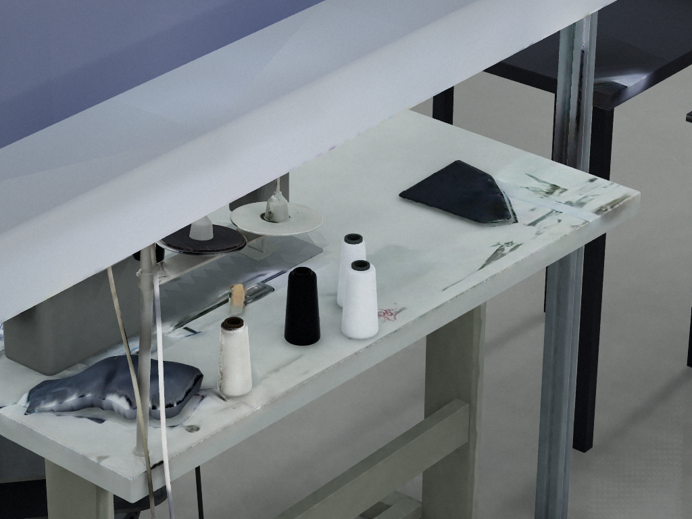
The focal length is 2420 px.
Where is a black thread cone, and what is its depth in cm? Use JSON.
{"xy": [305, 291], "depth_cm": 356.8}
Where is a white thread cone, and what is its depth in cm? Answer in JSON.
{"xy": [362, 290], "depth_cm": 359.2}
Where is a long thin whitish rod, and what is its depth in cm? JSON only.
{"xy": [171, 512], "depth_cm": 334.2}
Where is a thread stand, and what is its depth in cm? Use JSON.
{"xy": [195, 237], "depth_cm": 325.5}
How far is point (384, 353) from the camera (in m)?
3.65
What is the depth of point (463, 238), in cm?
392.4
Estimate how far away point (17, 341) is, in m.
3.53
